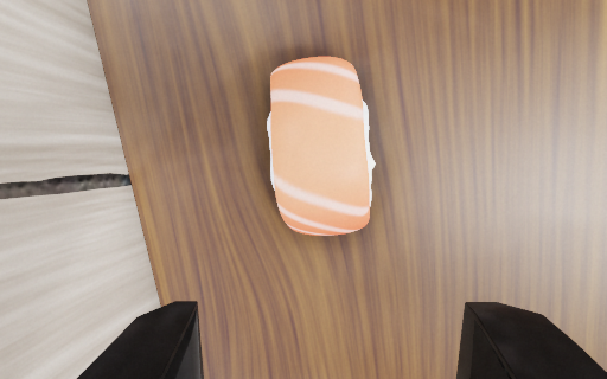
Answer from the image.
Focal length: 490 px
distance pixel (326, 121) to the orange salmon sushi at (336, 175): 1.7 centimetres
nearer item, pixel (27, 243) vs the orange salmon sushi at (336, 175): pixel (27, 243)
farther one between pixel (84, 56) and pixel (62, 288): pixel (84, 56)
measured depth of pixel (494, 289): 18.5 centimetres
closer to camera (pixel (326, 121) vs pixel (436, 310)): pixel (326, 121)
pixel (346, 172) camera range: 15.1 centimetres
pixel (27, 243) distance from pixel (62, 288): 1.9 centimetres
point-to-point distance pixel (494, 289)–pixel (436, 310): 2.3 centimetres
